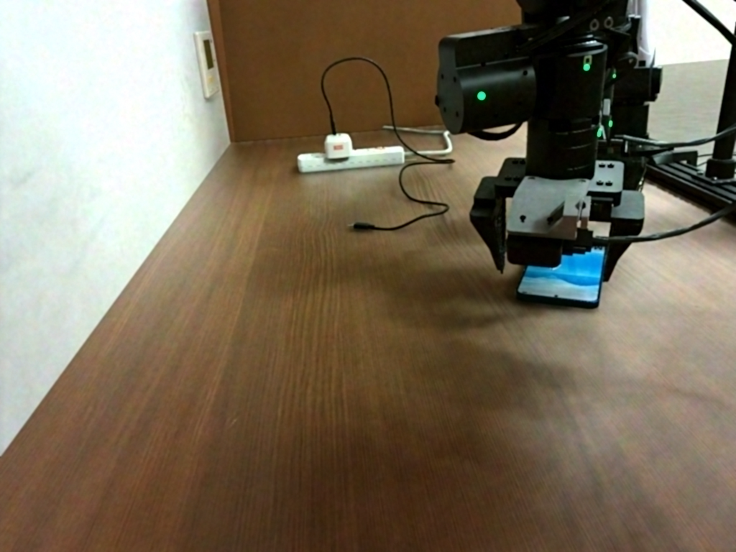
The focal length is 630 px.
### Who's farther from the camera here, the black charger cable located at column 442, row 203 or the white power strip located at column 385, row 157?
white power strip

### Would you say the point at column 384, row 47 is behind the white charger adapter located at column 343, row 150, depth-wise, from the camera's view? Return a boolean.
True

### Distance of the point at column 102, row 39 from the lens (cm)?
73.7

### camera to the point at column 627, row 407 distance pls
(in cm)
43.9

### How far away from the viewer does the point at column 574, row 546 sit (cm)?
33.2

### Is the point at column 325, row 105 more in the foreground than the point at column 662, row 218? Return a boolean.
False

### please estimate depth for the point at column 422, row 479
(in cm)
38.9

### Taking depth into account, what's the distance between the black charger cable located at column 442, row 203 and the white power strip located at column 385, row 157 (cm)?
33.0

